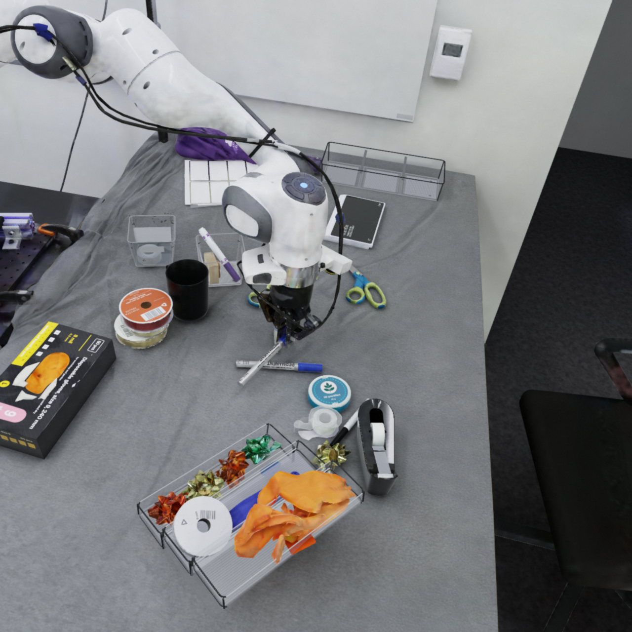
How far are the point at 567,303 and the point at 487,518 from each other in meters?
1.76

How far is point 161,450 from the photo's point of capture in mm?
1097

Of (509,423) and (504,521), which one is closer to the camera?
(504,521)

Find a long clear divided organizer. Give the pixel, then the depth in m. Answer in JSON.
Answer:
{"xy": [395, 185], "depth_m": 1.729}

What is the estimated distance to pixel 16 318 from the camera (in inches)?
50.49

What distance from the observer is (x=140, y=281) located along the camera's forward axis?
4.613 ft

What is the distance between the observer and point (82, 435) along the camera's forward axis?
3.625ft

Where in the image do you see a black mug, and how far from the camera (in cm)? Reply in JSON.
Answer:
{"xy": [193, 301], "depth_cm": 128.2}

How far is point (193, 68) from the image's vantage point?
41.02 inches

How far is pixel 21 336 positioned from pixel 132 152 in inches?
36.44

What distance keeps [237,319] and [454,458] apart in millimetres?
512

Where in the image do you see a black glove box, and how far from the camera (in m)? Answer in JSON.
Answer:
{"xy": [39, 419], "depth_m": 1.052}

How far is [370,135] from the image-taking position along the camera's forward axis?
1838mm

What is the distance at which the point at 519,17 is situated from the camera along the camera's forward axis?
1.57 meters

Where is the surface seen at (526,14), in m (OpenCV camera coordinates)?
(0.504, -0.723, 1.565)

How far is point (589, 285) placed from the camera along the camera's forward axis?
2721 millimetres

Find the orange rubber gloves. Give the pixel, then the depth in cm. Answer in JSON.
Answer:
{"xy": [312, 510], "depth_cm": 87.2}

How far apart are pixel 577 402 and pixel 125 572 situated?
3.778 feet

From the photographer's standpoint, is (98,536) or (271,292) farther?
(271,292)

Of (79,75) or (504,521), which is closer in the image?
(79,75)

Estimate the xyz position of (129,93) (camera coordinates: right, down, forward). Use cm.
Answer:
(-29.5, -35.2, 103.6)
